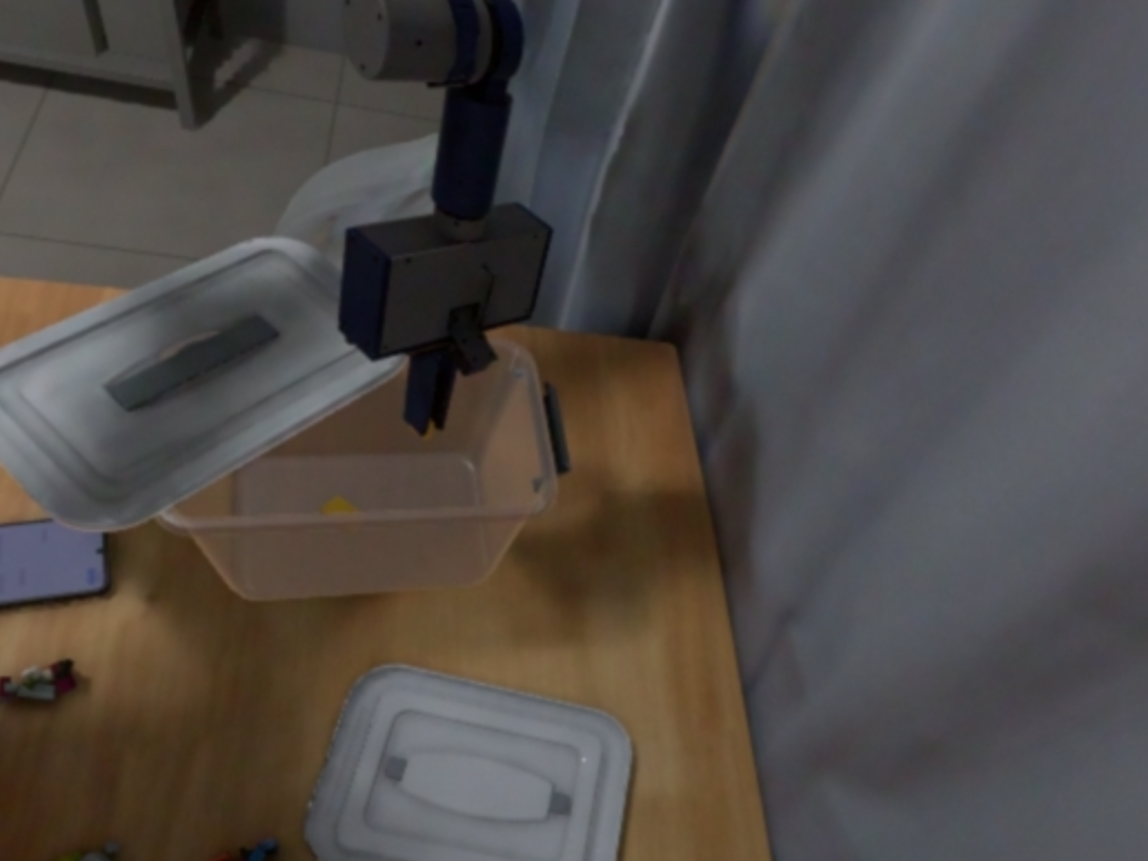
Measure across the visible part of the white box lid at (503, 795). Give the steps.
Real size ≈ 25.5 cm
Opposite edges: (324, 759), (622, 819)
Apparent size = √((622 - 324)² + (819 - 759)²) = 304 px
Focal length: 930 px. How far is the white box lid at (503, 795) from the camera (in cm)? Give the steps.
Distance = focal length · real size / apparent size = 930 · 25.5 / 304 = 78.0 cm
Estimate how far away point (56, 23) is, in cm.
194.4
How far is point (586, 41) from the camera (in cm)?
96.6
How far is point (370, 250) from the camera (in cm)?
61.5
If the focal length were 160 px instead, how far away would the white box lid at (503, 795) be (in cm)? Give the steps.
Distance = focal length · real size / apparent size = 160 · 25.5 / 304 = 13.4 cm
